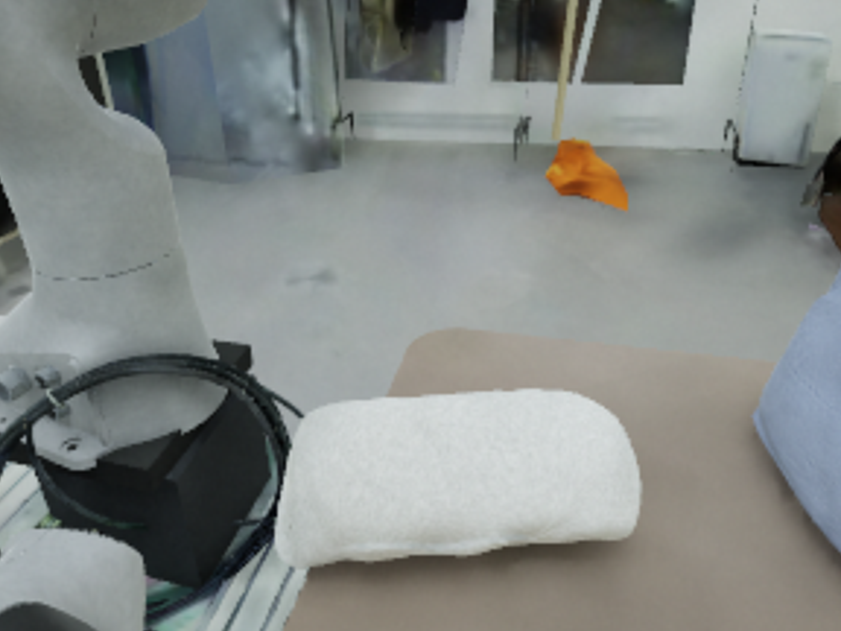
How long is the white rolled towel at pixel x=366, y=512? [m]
0.213

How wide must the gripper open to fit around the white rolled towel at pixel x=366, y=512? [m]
0.094

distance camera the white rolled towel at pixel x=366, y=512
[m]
0.407

